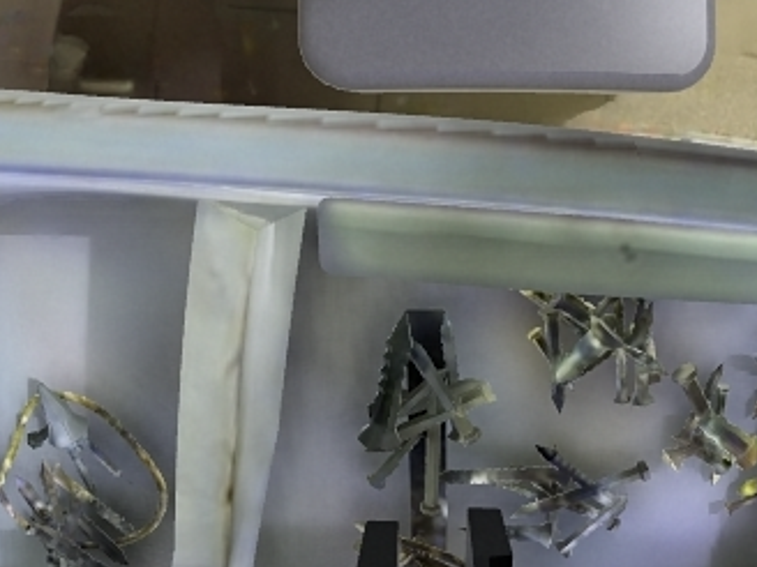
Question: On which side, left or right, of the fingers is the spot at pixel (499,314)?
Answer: Right, no doubt.

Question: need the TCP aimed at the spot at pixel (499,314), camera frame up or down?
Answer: The answer is up.

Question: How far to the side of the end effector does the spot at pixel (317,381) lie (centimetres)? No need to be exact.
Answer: Should be 3 centimeters left.

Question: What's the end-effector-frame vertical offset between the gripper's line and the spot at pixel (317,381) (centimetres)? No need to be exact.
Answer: You need 3 centimeters up.

